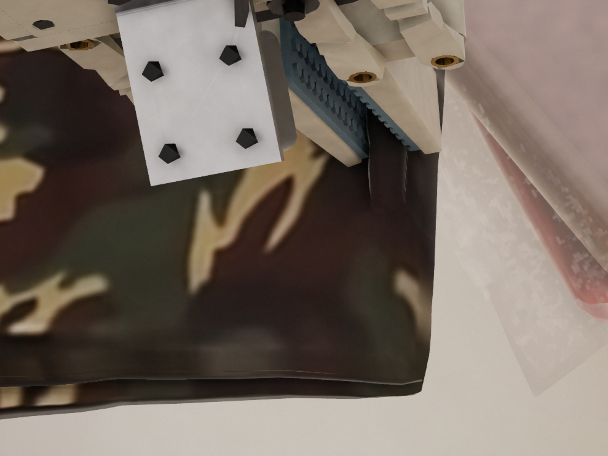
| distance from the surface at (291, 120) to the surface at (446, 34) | 48 millimetres |
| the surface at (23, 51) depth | 649 millimetres |
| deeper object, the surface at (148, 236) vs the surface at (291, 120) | The surface at (148, 236) |
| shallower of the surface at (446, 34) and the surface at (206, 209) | The surface at (446, 34) |
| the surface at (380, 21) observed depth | 534 millimetres |
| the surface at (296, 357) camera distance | 593 millimetres |
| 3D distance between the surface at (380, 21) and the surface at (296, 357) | 97 millimetres |
